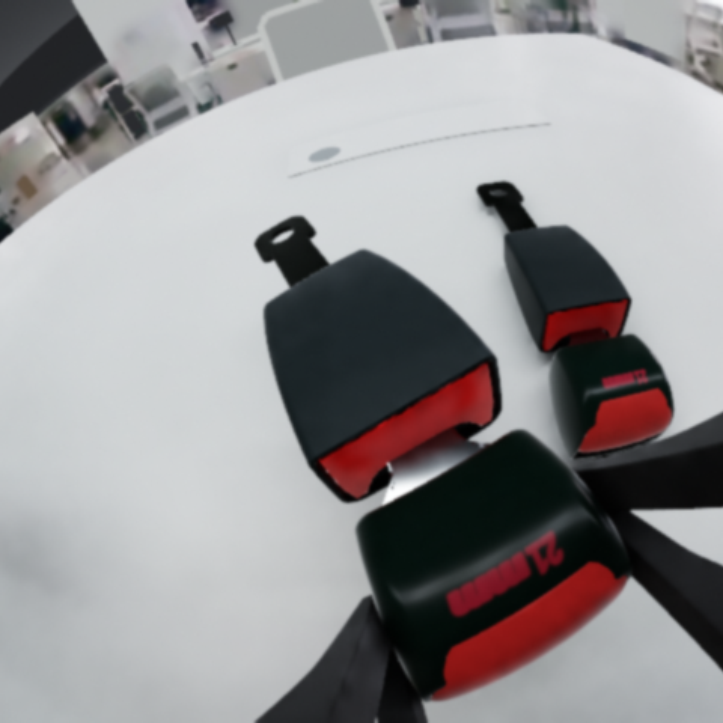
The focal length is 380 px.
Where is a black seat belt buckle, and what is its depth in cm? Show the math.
Pixel: (384, 336)
Opposite edges: (278, 387), (436, 294)
Apparent size = sqrt((436 - 278)^2 + (387 - 294)^2) = 183 px
Real size ≈ 4.6 cm
Distance = focal length * real size / apparent size = 380 * 4.6 / 183 = 9.6 cm
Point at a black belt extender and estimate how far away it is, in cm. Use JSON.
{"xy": [458, 529], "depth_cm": 6.2}
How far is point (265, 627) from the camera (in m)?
0.136
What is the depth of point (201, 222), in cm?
37.9
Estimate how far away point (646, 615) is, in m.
0.084
